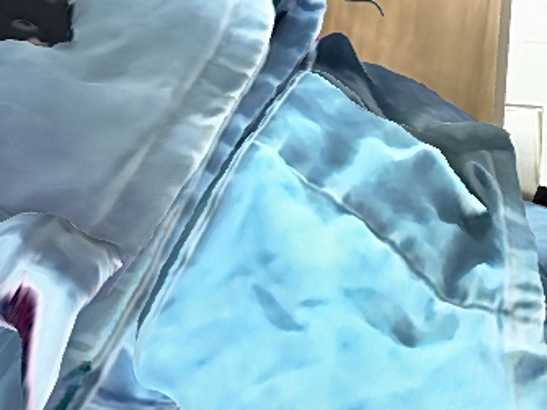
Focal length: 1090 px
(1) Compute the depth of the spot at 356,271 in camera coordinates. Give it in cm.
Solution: 39.6
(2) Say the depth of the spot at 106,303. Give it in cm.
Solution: 35.1
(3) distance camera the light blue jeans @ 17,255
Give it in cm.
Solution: 30.6
